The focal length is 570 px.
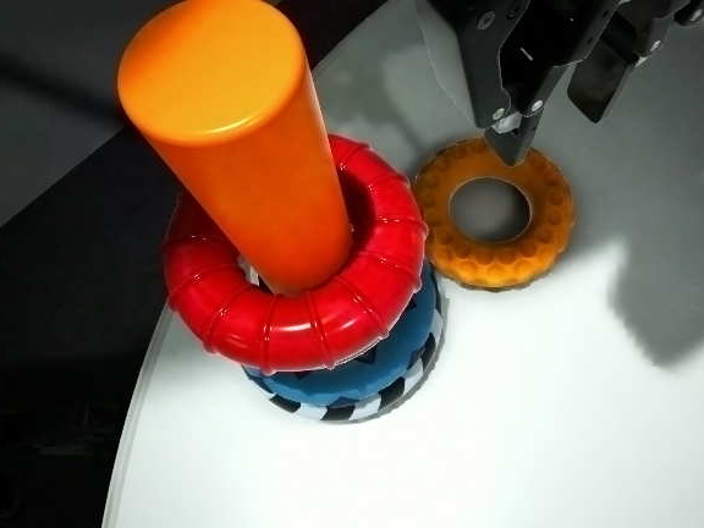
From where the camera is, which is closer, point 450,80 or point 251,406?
point 450,80

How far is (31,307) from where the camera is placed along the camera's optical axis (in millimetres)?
1513

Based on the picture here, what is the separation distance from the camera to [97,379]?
4.656 feet

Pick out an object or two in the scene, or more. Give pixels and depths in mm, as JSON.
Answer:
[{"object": "orange ring", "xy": [513, 270], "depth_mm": 276}, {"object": "red ring", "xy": [356, 319], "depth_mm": 182}]

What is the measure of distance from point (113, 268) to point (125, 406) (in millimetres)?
366

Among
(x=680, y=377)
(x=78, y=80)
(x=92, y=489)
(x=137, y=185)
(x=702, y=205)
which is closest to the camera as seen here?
(x=680, y=377)

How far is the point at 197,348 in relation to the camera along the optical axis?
30.2cm

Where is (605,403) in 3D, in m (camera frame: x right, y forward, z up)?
(0.123, 0.265, -0.068)

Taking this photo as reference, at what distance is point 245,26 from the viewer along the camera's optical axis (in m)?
0.124

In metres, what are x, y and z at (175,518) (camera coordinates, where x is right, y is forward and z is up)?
(-0.082, 0.272, -0.119)

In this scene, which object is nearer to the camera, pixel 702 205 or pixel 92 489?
pixel 702 205

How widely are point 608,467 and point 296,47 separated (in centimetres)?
23.5

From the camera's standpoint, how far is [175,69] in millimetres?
121

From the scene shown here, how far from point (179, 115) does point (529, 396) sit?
21.9 cm

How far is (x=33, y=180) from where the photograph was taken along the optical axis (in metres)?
1.596

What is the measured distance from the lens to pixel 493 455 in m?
0.264

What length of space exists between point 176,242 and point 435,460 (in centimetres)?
15.7

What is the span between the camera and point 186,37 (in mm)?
124
